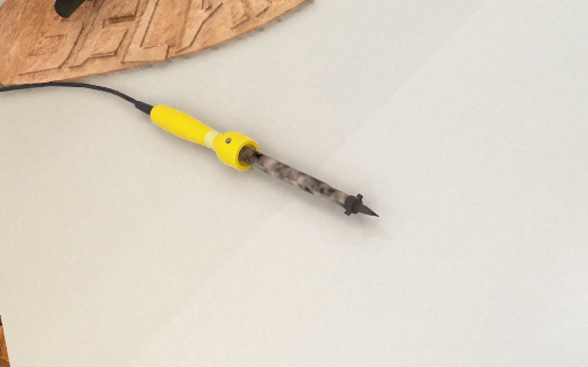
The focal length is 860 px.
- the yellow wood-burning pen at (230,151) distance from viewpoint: 567 mm
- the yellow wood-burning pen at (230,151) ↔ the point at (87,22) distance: 266 mm
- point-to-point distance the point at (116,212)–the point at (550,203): 304 mm
